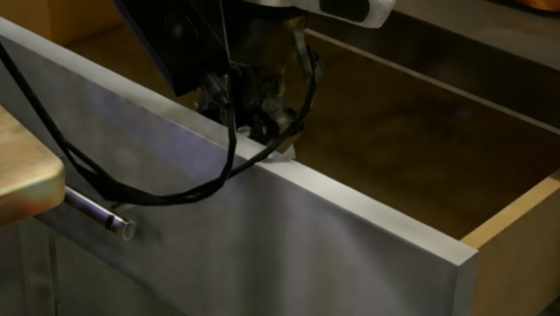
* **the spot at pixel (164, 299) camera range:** 0.807 meters
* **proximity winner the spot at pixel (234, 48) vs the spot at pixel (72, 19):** The spot at pixel (234, 48)
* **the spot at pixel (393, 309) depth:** 0.648 meters
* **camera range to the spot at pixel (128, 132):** 0.763 meters
